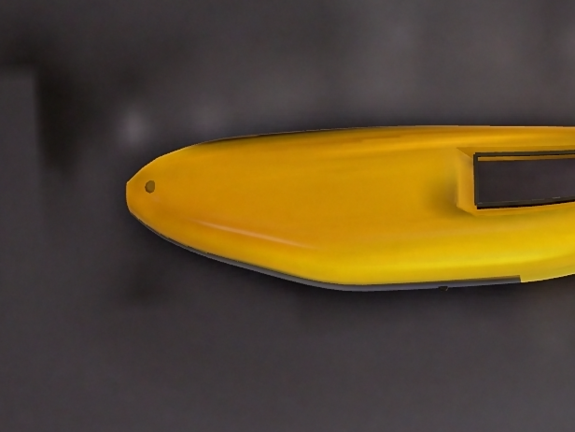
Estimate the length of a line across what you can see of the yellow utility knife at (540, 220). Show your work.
Physical size ≈ 2.4 cm
Endpoints: (540, 126), (541, 280)
Apparent size = √((541 - 540)² + (280 - 126)²) = 154 px
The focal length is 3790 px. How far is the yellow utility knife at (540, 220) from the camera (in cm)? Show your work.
Distance from the camera = focal length · physical size / apparent size = 3790 · 2.4 / 154 = 59.1 cm
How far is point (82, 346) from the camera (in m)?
0.599
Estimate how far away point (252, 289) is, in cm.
60.0
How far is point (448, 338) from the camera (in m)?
0.597
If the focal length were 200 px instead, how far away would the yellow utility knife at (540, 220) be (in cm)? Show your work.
Distance from the camera = focal length · physical size / apparent size = 200 · 2.4 / 154 = 3.1 cm
